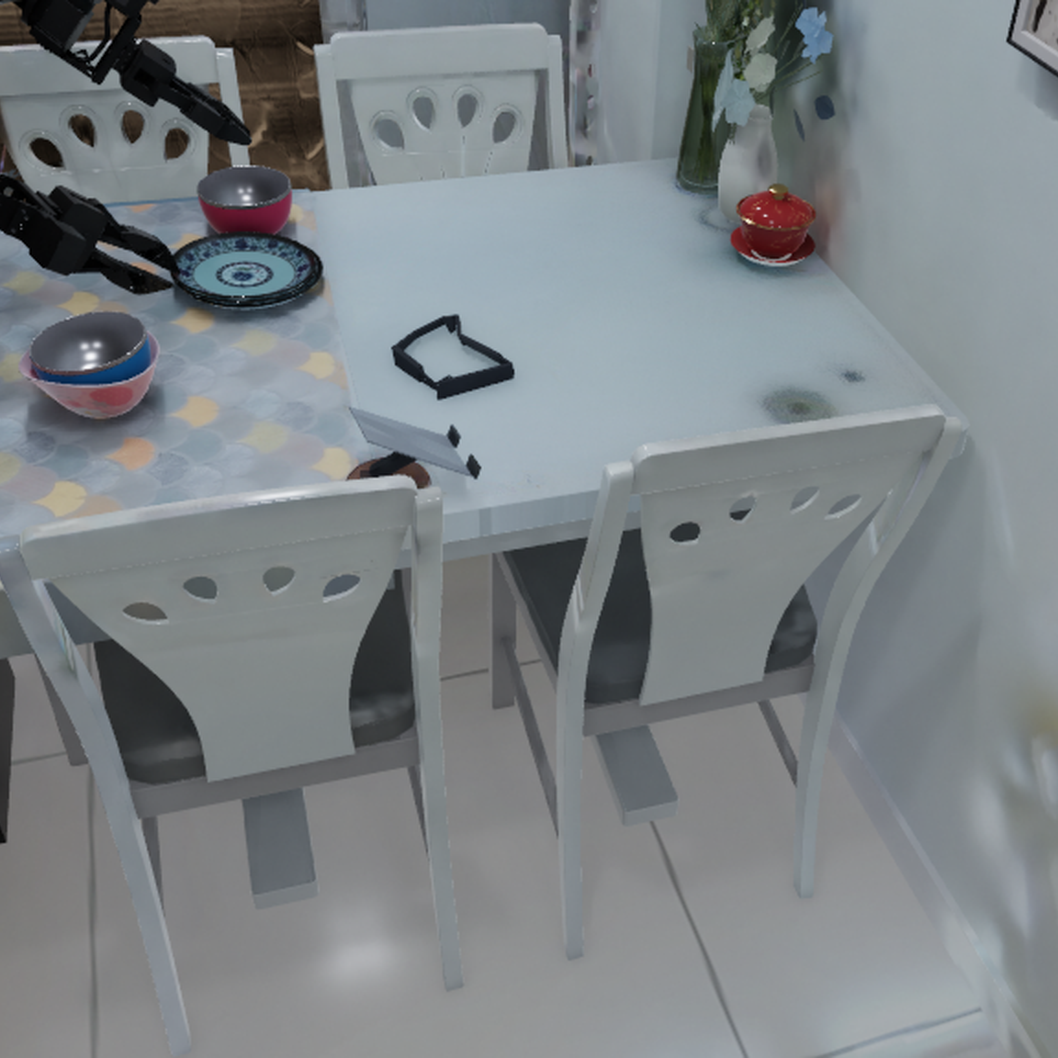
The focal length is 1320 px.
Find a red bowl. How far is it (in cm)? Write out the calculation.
Pixel: (261, 212)
Edges: (198, 197), (291, 201)
Apparent size = sqrt((291 - 198)^2 + (201 - 197)^2) = 93 px
Actual size ≈ 11.9 cm
Distance from the camera = focal length * actual size / apparent size = 1320 * 11.9 / 93 = 168.9 cm
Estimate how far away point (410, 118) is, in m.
2.05
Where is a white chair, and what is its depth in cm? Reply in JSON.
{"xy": [671, 618], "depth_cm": 154.4}
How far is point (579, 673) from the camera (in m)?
1.55
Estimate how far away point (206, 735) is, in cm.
147.0
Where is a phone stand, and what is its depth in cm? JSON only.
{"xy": [405, 454], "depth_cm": 135.8}
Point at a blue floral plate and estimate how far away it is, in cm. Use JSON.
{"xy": [243, 252], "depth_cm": 174.0}
